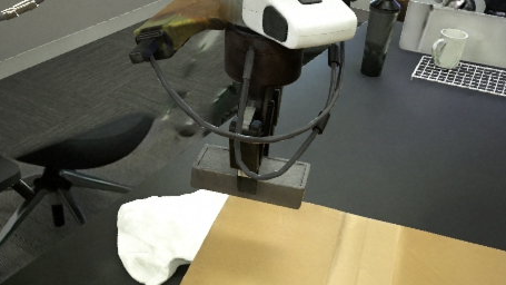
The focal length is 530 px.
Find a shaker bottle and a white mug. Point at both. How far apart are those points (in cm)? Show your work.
Shaker bottle: at (374, 48), depth ≈ 156.2 cm
White mug: at (449, 58), depth ≈ 163.4 cm
Offset across the image ≈ 25.4 cm
Depth offset = 163.4 - 156.2 = 7.2 cm
Straight-line distance = sqrt(offset across the image^2 + depth offset^2) = sqrt(25.4^2 + 7.2^2) = 26.4 cm
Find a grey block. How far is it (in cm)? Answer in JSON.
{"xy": [273, 190], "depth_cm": 56.0}
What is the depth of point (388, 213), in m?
1.096
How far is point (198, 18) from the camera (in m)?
0.462
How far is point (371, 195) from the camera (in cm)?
114.2
